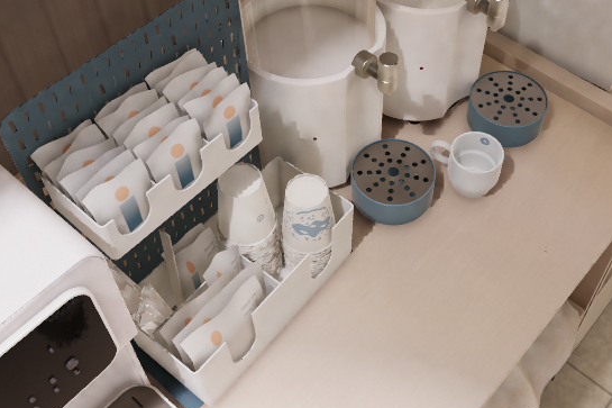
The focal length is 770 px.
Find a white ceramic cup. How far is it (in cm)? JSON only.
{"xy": [483, 172], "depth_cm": 104.7}
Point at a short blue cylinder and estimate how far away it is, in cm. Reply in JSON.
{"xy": [501, 133], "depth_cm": 114.6}
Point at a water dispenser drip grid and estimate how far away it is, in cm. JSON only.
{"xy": [125, 405], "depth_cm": 88.0}
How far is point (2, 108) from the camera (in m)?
1.014
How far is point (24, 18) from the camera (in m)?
0.967
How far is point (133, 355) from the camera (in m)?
0.841
